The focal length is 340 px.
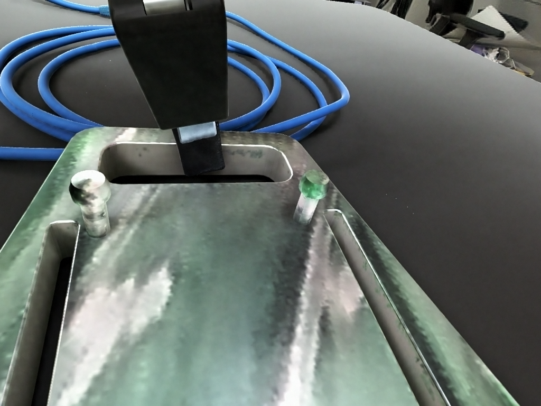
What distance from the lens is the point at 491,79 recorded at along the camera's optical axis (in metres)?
0.47

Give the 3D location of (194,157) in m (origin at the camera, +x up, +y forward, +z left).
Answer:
(0.023, 0.172, 0.038)

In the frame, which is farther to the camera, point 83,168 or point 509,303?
point 509,303

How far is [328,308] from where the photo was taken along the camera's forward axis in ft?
0.39

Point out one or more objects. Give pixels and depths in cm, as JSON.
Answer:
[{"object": "blue cable", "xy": [26, 111], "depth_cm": 19.1}]

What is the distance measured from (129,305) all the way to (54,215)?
0.158ft

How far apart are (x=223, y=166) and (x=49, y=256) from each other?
0.292ft

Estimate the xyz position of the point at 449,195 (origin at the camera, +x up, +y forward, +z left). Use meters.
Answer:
(0.005, 0.232, -0.122)

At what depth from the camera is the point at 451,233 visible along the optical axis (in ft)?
0.66

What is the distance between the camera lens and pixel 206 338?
0.337 feet

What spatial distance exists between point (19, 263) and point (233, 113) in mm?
182

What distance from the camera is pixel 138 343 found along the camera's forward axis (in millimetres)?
98

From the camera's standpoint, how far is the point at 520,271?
18.8cm

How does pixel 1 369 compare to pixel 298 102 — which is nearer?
pixel 1 369

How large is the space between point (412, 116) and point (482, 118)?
9.2cm

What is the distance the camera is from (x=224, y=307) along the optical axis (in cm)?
11.1

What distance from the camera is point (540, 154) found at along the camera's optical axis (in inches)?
12.31

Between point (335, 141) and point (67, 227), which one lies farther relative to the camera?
point (335, 141)
